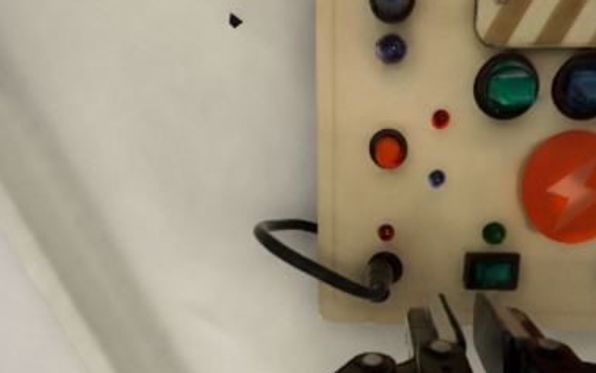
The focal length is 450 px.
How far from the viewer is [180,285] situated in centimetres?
23.1

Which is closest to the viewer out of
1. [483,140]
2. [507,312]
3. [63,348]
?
[507,312]

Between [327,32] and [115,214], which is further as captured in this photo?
[115,214]

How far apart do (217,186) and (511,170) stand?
0.130m

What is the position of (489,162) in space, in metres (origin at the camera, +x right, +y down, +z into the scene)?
(0.073, -0.009, 0.166)

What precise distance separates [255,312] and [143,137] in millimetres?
98

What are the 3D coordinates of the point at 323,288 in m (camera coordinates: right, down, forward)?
(0.011, 0.043, 0.186)

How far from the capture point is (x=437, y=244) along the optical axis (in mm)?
174

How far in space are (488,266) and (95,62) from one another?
7.51 inches

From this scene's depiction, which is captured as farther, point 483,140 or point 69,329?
point 69,329

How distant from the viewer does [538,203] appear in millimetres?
165

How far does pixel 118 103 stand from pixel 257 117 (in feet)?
0.208

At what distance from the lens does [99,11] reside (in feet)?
0.699

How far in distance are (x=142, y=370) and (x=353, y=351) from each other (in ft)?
0.340

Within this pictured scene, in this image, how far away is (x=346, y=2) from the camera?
16.5 cm

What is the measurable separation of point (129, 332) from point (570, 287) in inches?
7.93

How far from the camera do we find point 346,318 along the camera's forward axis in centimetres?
18.6

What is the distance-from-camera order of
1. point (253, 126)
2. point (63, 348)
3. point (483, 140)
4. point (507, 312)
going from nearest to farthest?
point (507, 312)
point (483, 140)
point (253, 126)
point (63, 348)

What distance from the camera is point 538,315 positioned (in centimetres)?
17.2

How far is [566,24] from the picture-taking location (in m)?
0.150

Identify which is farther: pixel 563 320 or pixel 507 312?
pixel 563 320

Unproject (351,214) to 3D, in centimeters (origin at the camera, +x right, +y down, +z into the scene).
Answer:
(2.2, 1.2, 17.8)

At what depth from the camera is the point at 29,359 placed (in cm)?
25.8
